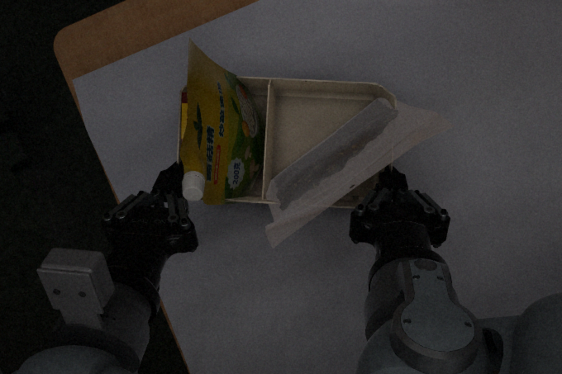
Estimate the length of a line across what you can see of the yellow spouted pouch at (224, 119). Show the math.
Physical span ≈ 14.9 cm
Edges: (218, 204), (228, 71)
Span in the image = √((228 − 218)² + (204 − 71)²) = 133 px
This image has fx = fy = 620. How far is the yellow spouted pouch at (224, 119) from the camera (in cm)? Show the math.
Distance = focal length × physical span / span in the image = 620 × 14.9 / 133 = 69.5 cm
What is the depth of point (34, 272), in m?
1.404
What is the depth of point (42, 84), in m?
1.376
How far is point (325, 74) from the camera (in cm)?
74.3
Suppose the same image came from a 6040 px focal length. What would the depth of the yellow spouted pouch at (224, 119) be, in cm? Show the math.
Distance = focal length × physical span / span in the image = 6040 × 14.9 / 133 = 676.7 cm
